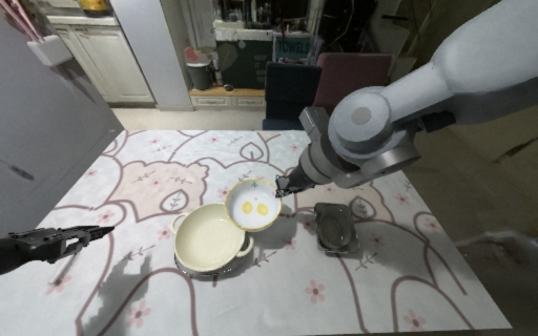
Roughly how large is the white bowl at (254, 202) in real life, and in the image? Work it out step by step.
Actual size ≈ 14.0 cm
Edges: (235, 225), (271, 184)
Size in pixels = sqrt((271 - 235)^2 + (225 - 184)^2) = 55 px
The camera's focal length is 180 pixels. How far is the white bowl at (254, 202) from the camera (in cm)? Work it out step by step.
Distance from the camera = focal length * actual size / size in pixels = 180 * 14.0 / 55 = 45.8 cm
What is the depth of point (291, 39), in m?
1.80
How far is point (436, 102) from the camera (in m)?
0.15
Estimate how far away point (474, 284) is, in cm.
44.2
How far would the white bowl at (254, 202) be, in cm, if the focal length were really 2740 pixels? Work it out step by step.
Distance from the camera = focal length * actual size / size in pixels = 2740 * 14.0 / 55 = 697.5 cm
